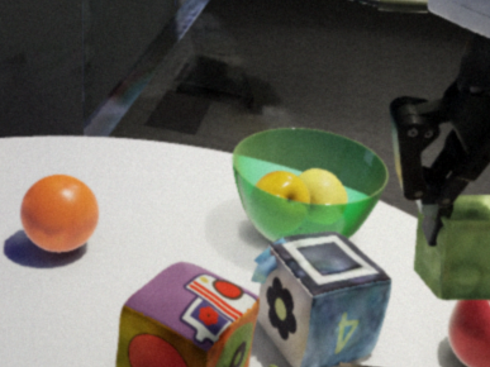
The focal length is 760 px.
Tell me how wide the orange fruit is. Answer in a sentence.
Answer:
It measures about 6.9cm.
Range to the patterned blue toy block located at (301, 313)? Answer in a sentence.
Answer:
It's roughly 58.2cm from the lens.
